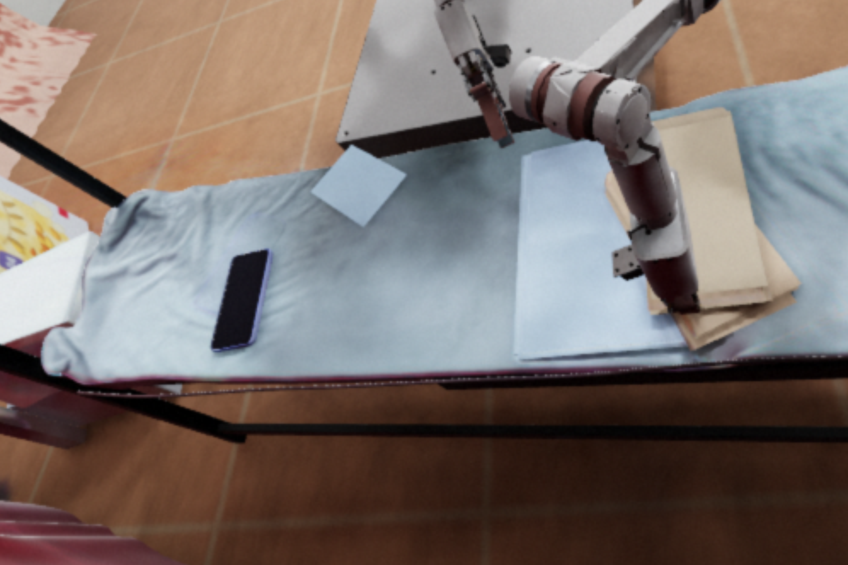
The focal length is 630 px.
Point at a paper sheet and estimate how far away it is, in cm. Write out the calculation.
Position in the image: (363, 191)
Opposite edges: (337, 209), (377, 160)
Apparent size = √((377 − 337)² + (209 − 160)²) = 63 px
Physical size ≈ 10.3 cm
Distance = focal length × physical size / apparent size = 630 × 10.3 / 63 = 103.0 cm
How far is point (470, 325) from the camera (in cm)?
79.3
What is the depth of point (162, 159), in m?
2.122
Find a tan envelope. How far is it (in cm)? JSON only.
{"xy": [777, 264], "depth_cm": 67.0}
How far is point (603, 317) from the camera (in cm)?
72.3
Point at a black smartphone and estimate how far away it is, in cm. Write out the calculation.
Position in the image: (237, 291)
Opposite edges: (231, 350), (253, 252)
Apparent size = √((253 − 231)² + (350 − 252)²) = 100 px
Physical size ≈ 16.0 cm
Distance = focal length × physical size / apparent size = 630 × 16.0 / 100 = 100.8 cm
